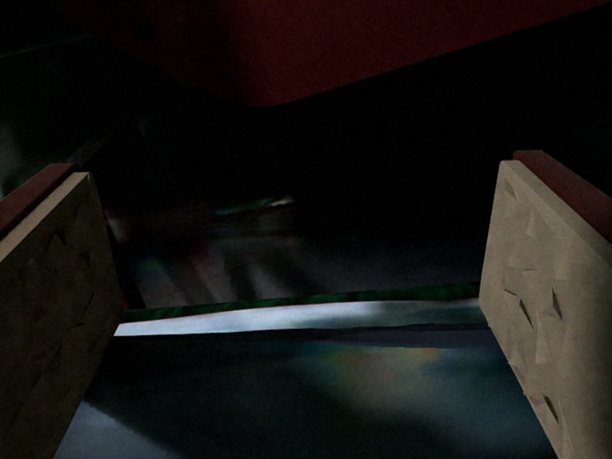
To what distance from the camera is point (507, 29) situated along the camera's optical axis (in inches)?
14.02

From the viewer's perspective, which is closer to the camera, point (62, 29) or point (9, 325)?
point (9, 325)

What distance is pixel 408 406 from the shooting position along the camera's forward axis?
0.069m

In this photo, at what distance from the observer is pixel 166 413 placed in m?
0.068

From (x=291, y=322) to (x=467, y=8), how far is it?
29.0cm

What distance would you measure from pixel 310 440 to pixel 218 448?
0.041 feet

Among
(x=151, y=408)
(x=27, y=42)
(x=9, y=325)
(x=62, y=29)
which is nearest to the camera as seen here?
(x=9, y=325)

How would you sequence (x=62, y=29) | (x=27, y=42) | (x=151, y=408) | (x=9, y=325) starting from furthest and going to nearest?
(x=62, y=29) → (x=27, y=42) → (x=151, y=408) → (x=9, y=325)

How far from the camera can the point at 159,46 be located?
1.182 feet

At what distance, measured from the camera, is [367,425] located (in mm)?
70

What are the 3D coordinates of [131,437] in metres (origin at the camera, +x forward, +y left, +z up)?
(0.068, 0.023, -0.027)

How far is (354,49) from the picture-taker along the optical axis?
362 millimetres

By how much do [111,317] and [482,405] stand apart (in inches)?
1.99

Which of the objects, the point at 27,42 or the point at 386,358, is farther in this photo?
the point at 27,42

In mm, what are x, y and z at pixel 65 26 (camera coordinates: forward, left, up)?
(392, 182, 153)

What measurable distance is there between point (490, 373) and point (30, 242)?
2.27 inches

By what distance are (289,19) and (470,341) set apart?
0.321 meters

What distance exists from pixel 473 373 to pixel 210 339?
1.40 inches

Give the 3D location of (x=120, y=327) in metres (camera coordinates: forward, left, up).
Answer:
(0.144, 0.052, -0.027)

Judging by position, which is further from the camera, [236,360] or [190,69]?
[190,69]

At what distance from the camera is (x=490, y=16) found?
0.352 m

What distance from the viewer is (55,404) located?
0.054 meters

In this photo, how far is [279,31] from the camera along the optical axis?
35.6 cm
